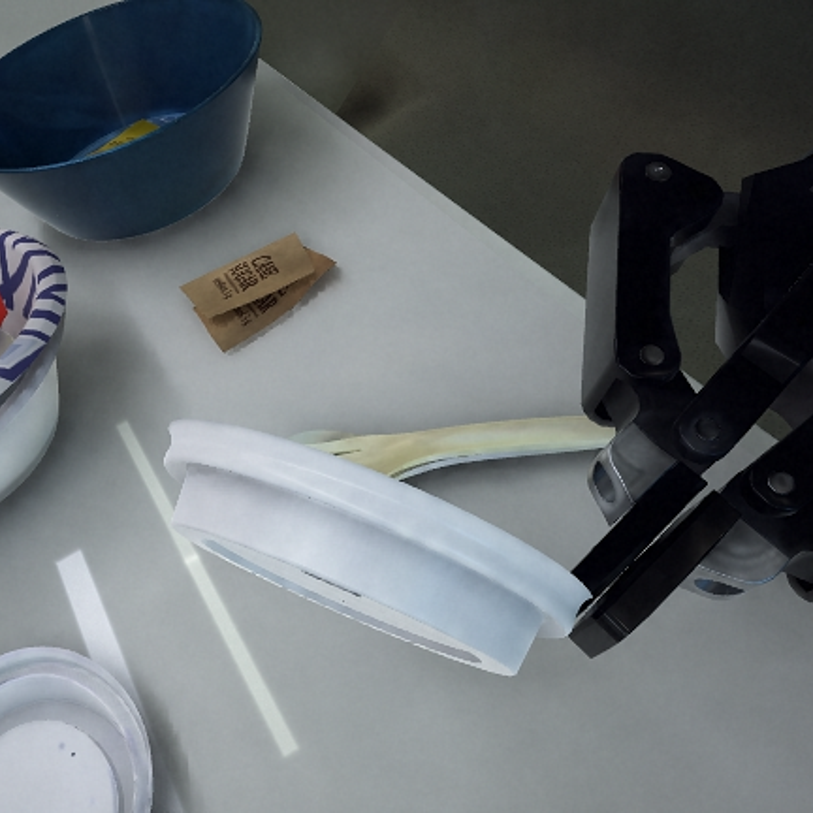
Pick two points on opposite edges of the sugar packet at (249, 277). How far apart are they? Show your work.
Actual size ≈ 5.7 cm
Endpoints: (194, 304), (304, 252)
Size in the image = √((304 - 194)² + (304 - 252)²) = 122 px
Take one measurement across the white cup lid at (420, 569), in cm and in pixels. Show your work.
Actual size ≈ 8.7 cm
Endpoints: (163, 459), (569, 633)
Size in the image = √((569 - 163)² + (633 - 459)²) = 442 px
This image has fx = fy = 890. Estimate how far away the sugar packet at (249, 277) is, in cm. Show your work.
Distance from the camera = focal length × actual size / size in the image = 890 × 5.7 / 122 = 41.6 cm
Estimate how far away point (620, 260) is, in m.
0.194
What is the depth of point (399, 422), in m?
0.338
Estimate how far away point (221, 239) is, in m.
0.451
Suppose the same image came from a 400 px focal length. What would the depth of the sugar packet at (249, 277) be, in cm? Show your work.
Distance from the camera = focal length × actual size / size in the image = 400 × 5.7 / 122 = 18.7 cm
